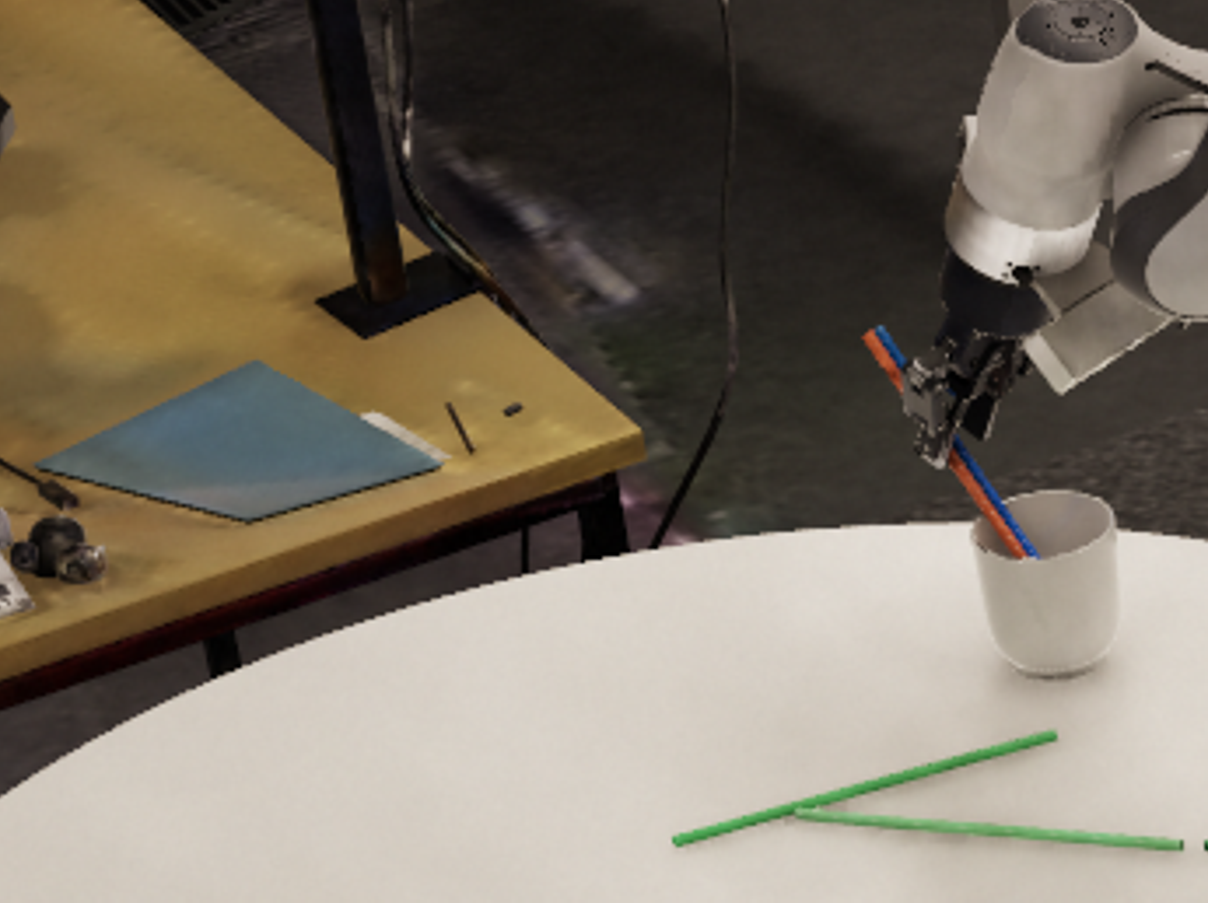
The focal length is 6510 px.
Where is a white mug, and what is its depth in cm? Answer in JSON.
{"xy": [1041, 621], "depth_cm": 406.0}
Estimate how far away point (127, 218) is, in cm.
494.5
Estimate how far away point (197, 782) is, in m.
4.13
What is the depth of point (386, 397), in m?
4.59
